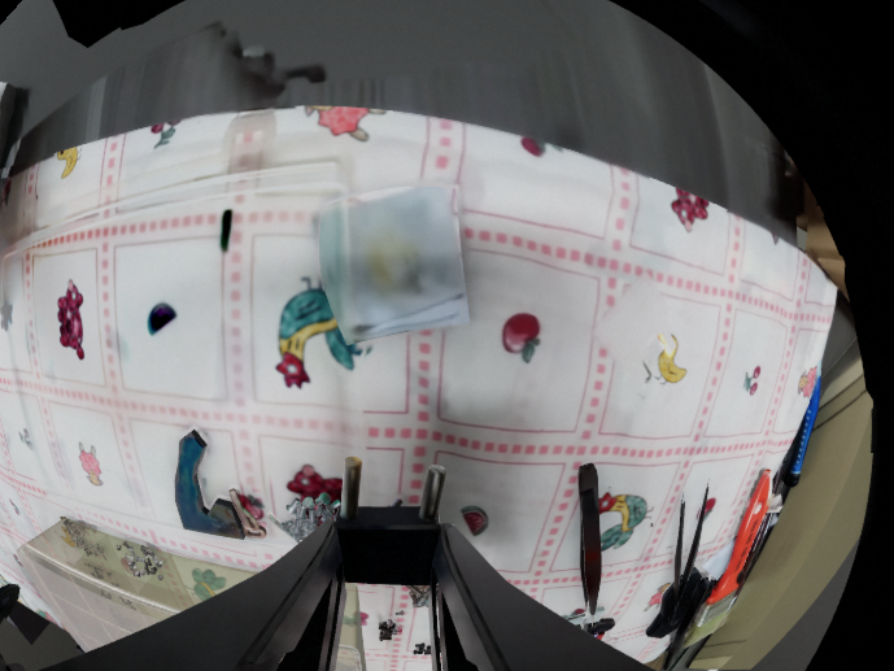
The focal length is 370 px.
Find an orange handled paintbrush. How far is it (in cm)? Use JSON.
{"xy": [715, 617], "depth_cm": 18.6}
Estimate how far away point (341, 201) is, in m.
0.12
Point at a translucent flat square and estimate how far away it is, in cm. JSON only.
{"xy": [373, 248], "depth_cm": 12.1}
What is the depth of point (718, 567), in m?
0.18
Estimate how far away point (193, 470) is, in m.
0.14
